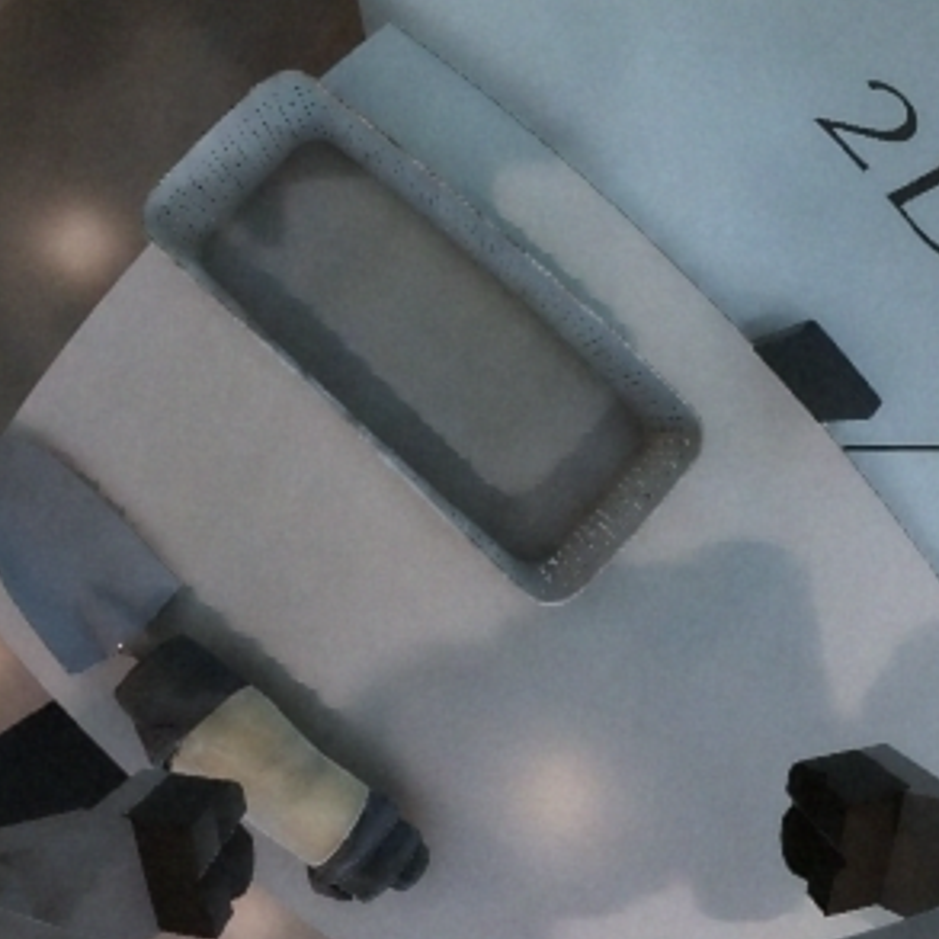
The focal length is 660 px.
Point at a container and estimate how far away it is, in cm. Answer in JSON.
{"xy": [411, 373], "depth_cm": 30.1}
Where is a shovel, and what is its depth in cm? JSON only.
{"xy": [293, 793], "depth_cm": 25.4}
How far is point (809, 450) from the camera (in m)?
0.31
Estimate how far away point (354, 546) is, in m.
0.30
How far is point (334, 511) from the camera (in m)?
0.30
